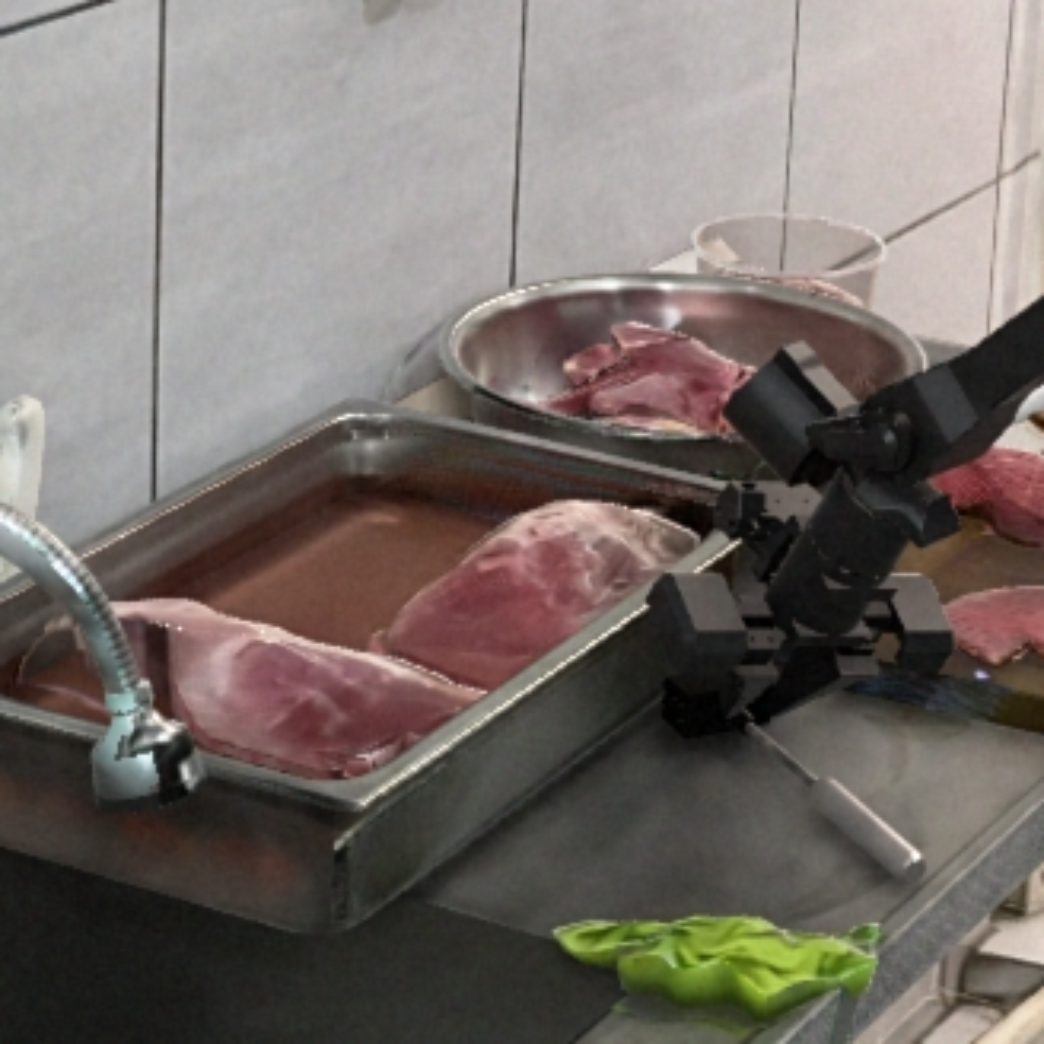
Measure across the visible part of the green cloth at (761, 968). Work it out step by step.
True size ≈ 15.8 cm
Endpoints: (579, 959), (871, 975)
Size in pixels = sqrt((871 - 579)^2 + (975 - 959)^2) = 292 px
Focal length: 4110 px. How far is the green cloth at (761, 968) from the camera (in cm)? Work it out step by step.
Distance from the camera = focal length * true size / size in pixels = 4110 * 15.8 / 292 = 222.4 cm
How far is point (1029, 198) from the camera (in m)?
3.806
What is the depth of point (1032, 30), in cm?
375.0
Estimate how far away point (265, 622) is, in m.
2.477
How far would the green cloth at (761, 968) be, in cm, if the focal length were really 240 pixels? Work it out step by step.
Distance from the camera = focal length * true size / size in pixels = 240 * 15.8 / 292 = 13.0 cm
